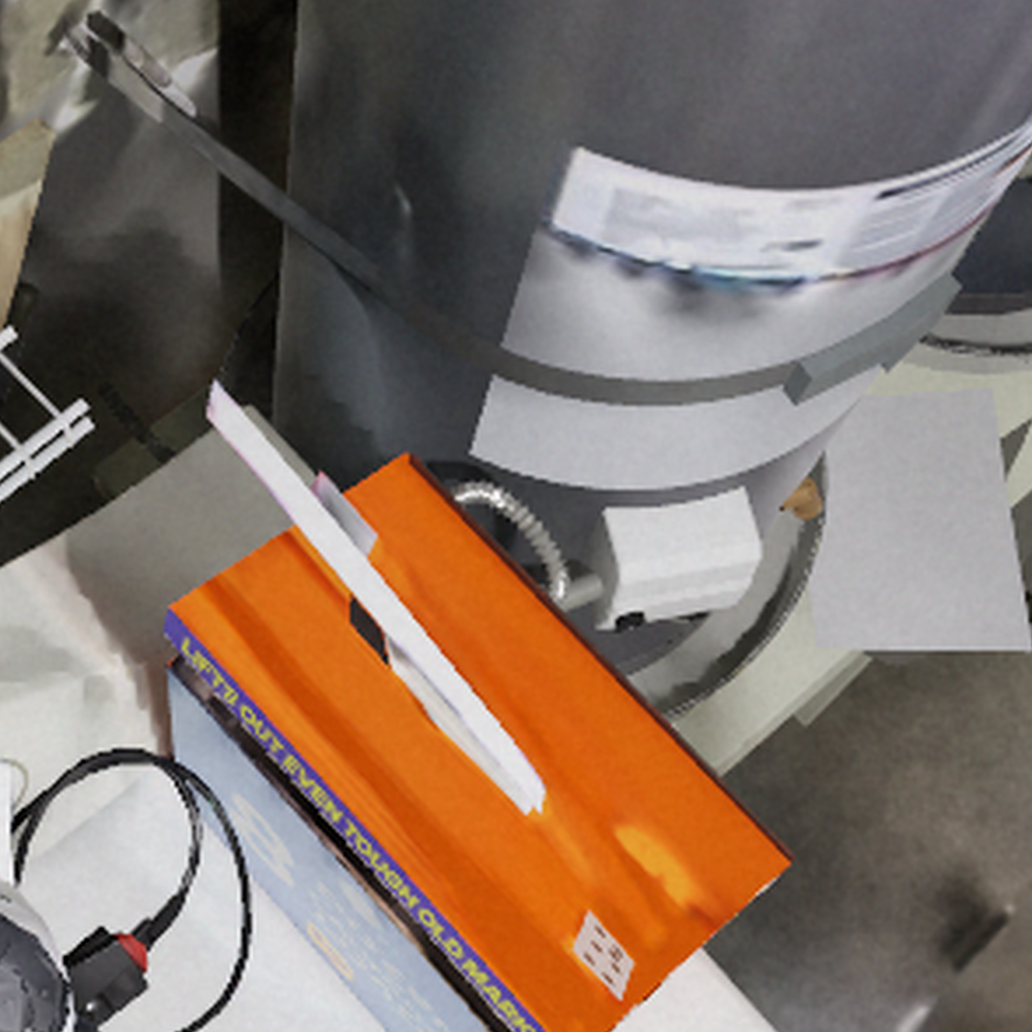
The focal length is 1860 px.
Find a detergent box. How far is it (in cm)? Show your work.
Location: (414, 844)
Opposite edges: (234, 566), (643, 1003)
Span in pixels = sqrt((643 - 234)^2 + (1003 - 566)^2) = 599 px
True span: about 28.4 cm
Depth = focal length * true span / span in pixels = 1860 * 28.4 / 599 = 88.2 cm
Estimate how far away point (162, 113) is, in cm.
124.6
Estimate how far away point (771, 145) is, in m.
0.935
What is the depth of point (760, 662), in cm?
178.0
